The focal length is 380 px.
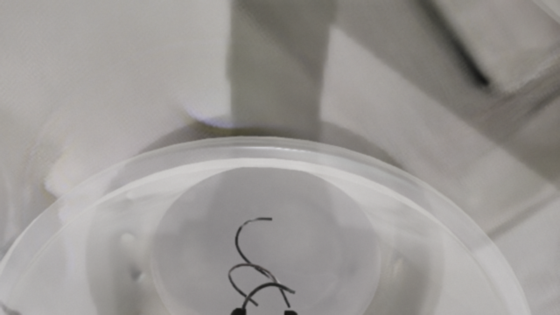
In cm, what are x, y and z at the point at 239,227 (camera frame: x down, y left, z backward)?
(2.2, 1.3, -11.8)

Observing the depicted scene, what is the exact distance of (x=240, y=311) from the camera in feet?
0.319

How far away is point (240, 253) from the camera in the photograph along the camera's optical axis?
121 mm

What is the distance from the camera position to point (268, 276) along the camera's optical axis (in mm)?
125

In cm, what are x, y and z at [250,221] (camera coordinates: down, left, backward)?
(2.0, 0.9, -11.7)

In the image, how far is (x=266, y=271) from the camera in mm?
120

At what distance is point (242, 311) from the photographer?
9.7 cm

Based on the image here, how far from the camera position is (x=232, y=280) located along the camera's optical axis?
0.411 feet

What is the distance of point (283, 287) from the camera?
9.6cm

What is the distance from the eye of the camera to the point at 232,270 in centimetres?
12.2
